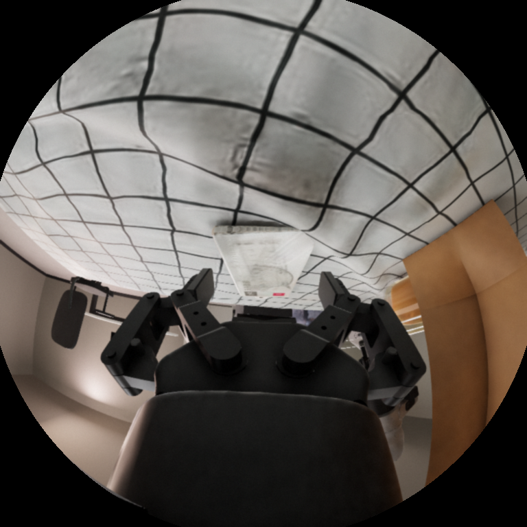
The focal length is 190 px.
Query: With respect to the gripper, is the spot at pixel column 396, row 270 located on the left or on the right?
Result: right
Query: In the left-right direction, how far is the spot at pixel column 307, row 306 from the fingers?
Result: right by 8 centimeters
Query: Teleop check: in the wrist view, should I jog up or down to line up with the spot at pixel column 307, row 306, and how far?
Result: down by 15 centimeters
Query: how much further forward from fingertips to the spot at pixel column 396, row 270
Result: approx. 5 centimeters
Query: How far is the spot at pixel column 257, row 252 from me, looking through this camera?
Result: approx. 16 centimeters
